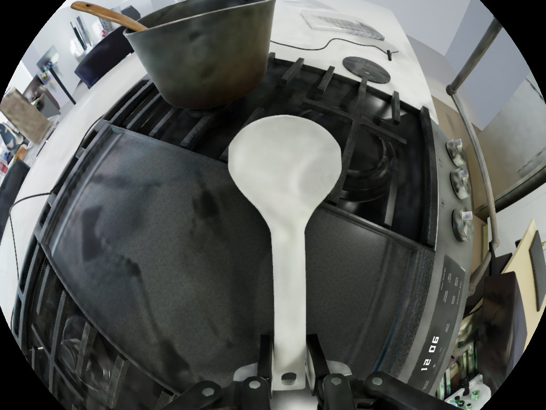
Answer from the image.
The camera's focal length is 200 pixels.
### Does the range knob at 464,192 appear deeper in the image than the flat rectangular slab at 319,18? True or false?
False

### Does the white ladle at 269,159 appear deeper in the image than the spot at 304,332? True or false?
True

### Does the wooden ladle at 137,26 appear deeper in the image than the spot at 81,193? True or false?
False

### Does the spot at 153,202 appear deeper in the image than the spot at 313,148? True or false?
True

### Does the spot at 198,150 appear deeper in the image than the spot at 404,344? True or false?
True

### In this picture, how far from the camera is the black stovetop grate at 65,297? Answer in cm.
Around 12.9 cm.

### What's the distance from my viewpoint to the spot at 277,408? Answer in cm.
Depth: 11.1 cm.

### Compute the norm of the vector from the range knob at 464,192 to the black stovetop grate at 65,297. Answer in cm.
Straight line: 56.4 cm.

